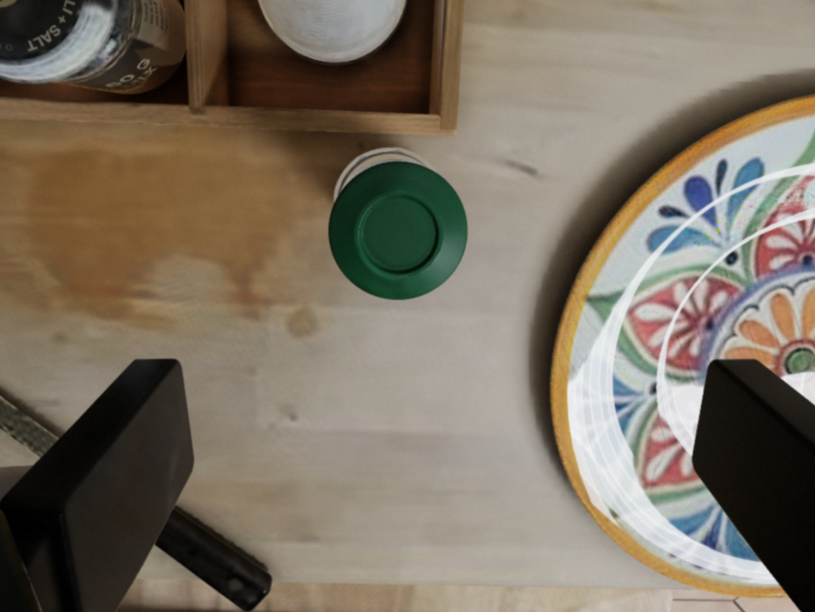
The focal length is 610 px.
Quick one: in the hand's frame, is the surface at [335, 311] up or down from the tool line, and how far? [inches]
It's 2.2 inches down.
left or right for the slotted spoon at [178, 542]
It's left for the slotted spoon at [178, 542].
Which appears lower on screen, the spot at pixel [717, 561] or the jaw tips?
In the 2D image, the spot at pixel [717, 561] appears lower than the jaw tips.
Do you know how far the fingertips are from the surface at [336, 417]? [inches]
8.3 inches from the fingertips.
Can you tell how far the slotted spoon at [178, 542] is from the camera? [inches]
The depth is 12.3 inches.
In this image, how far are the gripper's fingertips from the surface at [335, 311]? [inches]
The gap is 7.5 inches.
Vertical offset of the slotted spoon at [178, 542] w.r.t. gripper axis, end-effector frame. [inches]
You need 6.8 inches down.
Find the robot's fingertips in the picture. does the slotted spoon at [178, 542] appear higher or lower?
In the picture, the slotted spoon at [178, 542] appears lower than the robot's fingertips.
